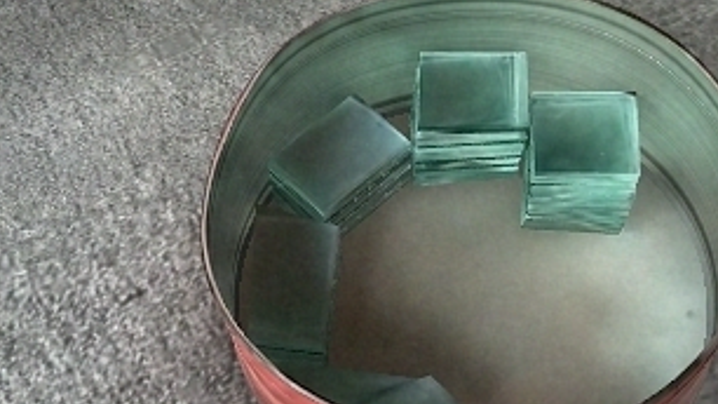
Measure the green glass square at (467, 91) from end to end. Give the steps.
Physical size ≈ 4.9 cm
Edge pixels: (420, 91), (527, 91)
Apparent size = 527 - 420 = 107 px
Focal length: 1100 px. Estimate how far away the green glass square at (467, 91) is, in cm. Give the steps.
Depth = focal length * physical size / apparent size = 1100 * 4.9 / 107 = 50.4 cm
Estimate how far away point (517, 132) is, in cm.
50.0
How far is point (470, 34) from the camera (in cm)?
51.8
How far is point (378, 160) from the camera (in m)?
0.509
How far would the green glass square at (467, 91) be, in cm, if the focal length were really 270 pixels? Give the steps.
Depth = focal length * physical size / apparent size = 270 * 4.9 / 107 = 12.4 cm
